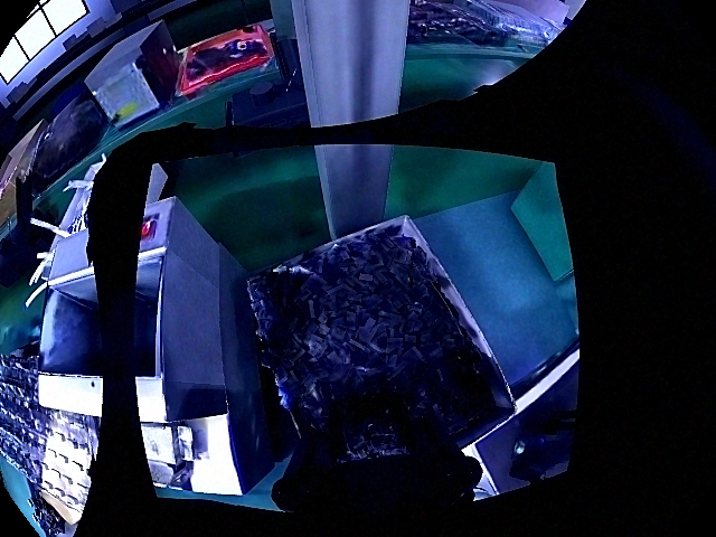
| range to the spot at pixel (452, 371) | 19.5 cm |
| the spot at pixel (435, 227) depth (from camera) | 29.8 cm |
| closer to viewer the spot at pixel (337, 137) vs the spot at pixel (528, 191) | the spot at pixel (337, 137) |
